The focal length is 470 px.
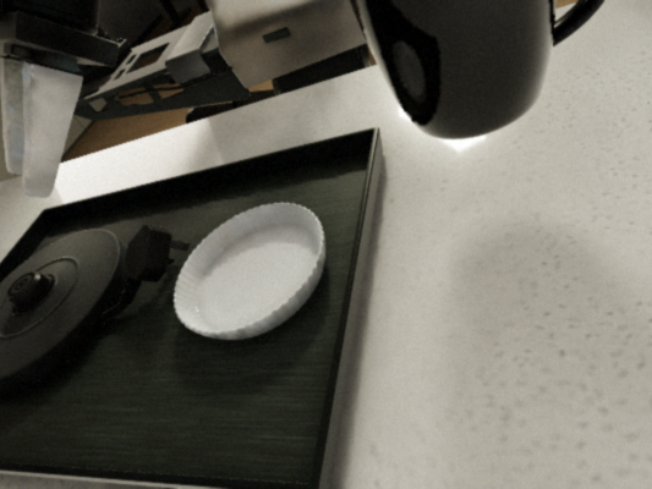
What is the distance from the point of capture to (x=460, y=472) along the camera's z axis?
0.180 metres

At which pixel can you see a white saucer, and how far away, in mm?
(239, 294), 287 mm

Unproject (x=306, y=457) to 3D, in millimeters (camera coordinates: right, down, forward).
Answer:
(-8, 93, 203)

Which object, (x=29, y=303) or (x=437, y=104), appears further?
(x=29, y=303)

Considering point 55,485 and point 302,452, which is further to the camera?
point 55,485

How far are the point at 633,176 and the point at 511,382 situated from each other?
13.2 cm

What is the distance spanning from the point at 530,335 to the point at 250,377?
13.9cm

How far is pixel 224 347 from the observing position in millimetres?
267

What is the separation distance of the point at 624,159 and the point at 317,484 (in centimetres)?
22.6

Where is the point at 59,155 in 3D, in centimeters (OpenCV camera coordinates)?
(-16.6, -5.5, 29.3)

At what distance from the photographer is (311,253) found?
0.286 metres

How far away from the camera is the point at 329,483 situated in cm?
19.2

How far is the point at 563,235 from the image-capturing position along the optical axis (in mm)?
233

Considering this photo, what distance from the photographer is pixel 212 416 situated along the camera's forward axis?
0.238 m

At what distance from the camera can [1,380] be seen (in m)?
0.304

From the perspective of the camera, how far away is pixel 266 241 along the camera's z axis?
312 millimetres

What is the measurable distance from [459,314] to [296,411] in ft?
0.297
